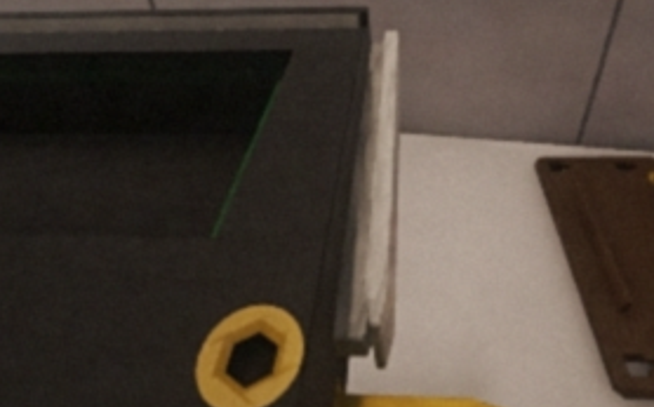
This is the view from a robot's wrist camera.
Q1. Compute the norm of the vector from the surface at (15, 17) to the board @ (648, 309).
A1. About 34.7 centimeters, straight-line.

Q2. Depth reading at the board @ (648, 309)?
A2. About 27.8 centimeters from the camera.

Q3. Measure the straight-line distance from the surface at (27, 264) to the surface at (389, 398).
A3. The distance is about 5.5 centimeters.

